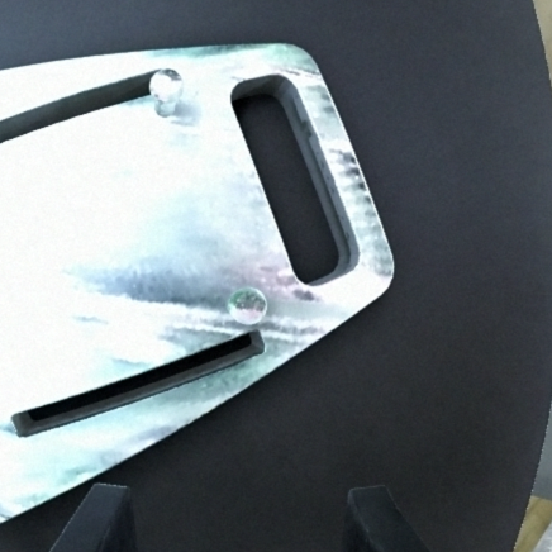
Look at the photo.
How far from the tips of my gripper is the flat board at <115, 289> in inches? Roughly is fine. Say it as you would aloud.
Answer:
four inches
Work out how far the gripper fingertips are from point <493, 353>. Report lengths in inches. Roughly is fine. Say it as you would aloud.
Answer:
seven inches
